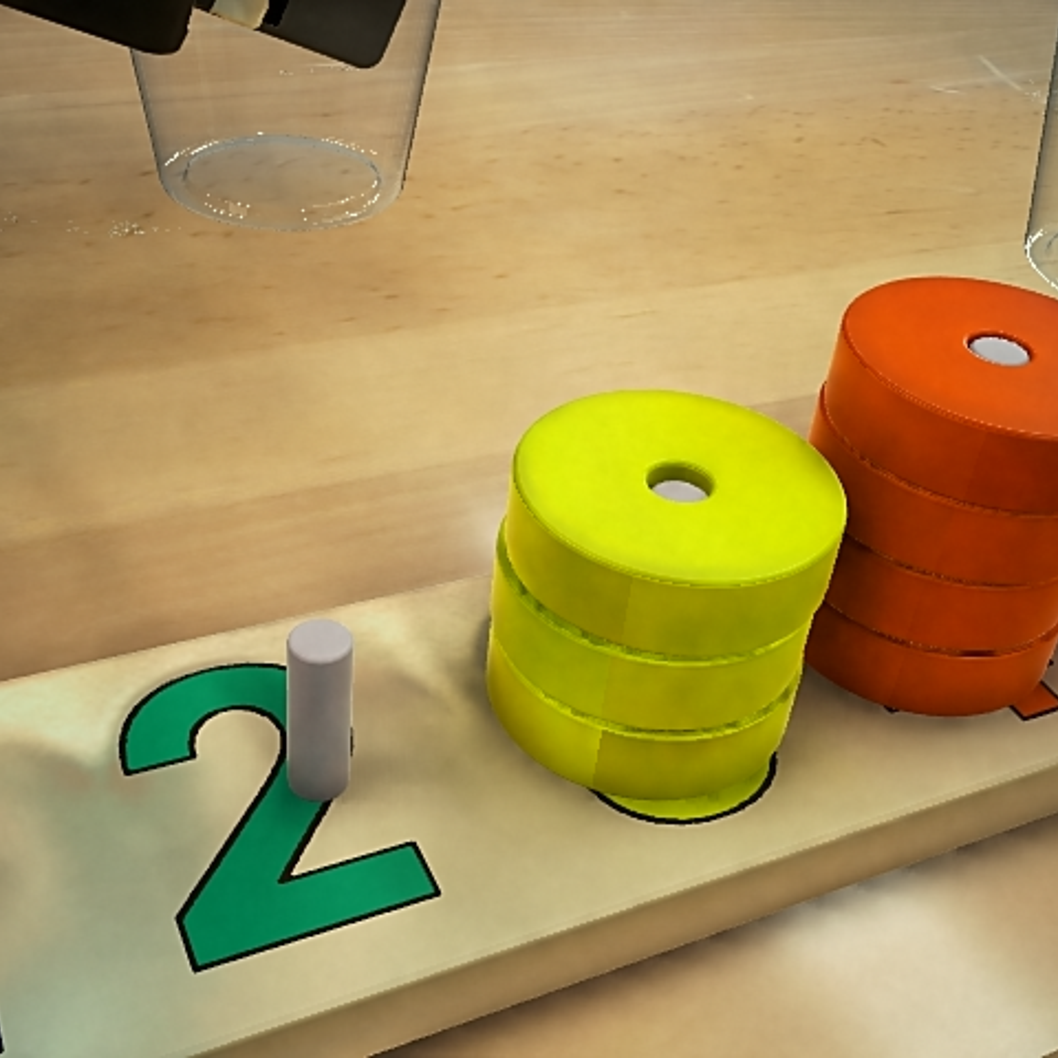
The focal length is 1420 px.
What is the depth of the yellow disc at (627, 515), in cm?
15.0
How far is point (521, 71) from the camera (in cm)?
37.6
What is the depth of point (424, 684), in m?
0.171
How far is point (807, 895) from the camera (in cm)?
16.3
